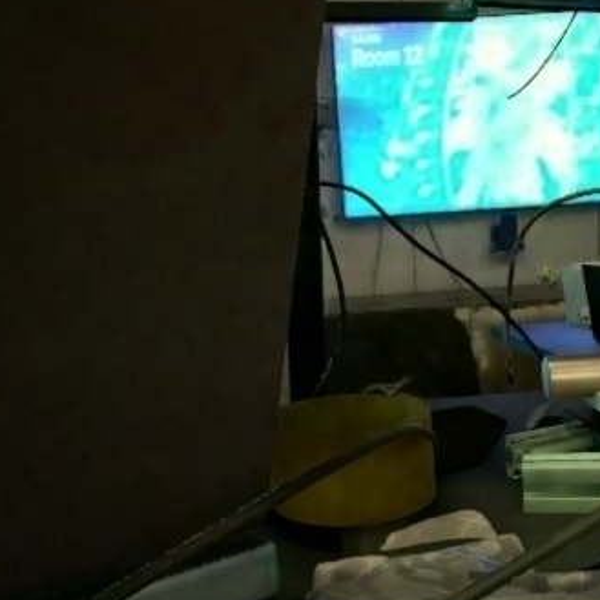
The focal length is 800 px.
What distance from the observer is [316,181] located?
587mm

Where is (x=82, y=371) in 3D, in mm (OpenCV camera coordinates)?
(-72, 24, 273)

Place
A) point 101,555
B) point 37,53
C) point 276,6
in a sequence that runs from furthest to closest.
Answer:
1. point 101,555
2. point 276,6
3. point 37,53

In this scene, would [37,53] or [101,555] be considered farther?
[101,555]

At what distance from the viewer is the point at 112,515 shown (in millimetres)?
297

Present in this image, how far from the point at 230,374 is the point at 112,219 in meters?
0.077

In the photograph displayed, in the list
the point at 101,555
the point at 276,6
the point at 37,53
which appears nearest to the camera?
the point at 37,53

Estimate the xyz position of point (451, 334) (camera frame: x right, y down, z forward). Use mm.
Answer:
(469, 107, 2457)

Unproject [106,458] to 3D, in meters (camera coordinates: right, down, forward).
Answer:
(-0.069, 0.057, 0.288)

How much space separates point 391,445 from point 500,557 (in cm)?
8.5

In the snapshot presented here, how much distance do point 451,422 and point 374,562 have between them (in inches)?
10.71

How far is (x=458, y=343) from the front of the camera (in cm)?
244.7

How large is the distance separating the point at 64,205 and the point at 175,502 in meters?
0.124

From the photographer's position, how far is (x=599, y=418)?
1.535ft

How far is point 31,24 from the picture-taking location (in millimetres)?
233

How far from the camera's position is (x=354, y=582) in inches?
11.86

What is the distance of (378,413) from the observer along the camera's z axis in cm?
46.3

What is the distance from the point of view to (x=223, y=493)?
32.2 cm

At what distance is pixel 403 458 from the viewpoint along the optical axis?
39.6 cm

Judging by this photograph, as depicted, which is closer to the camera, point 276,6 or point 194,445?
point 276,6

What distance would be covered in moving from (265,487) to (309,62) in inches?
6.63

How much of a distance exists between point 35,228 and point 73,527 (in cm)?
11.0

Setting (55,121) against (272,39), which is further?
(272,39)
